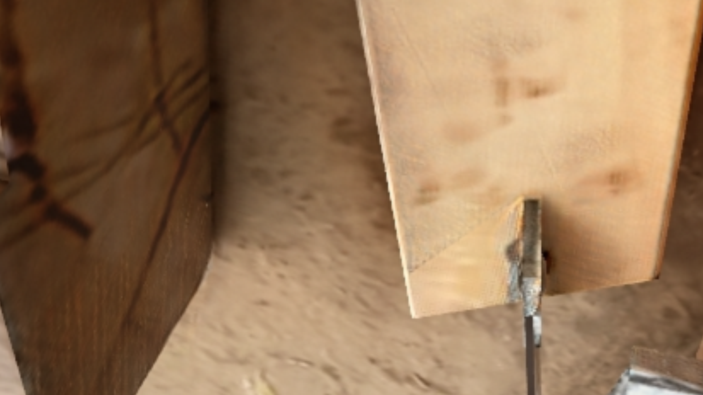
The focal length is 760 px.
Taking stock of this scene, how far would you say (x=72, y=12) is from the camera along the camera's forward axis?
0.491 ft

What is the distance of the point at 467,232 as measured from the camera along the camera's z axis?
0.221 meters

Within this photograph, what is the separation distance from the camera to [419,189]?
0.213 meters

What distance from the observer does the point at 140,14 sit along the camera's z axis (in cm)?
17.8

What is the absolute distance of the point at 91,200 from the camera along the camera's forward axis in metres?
0.178

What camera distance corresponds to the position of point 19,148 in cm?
14.6

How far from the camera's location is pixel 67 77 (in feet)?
0.501
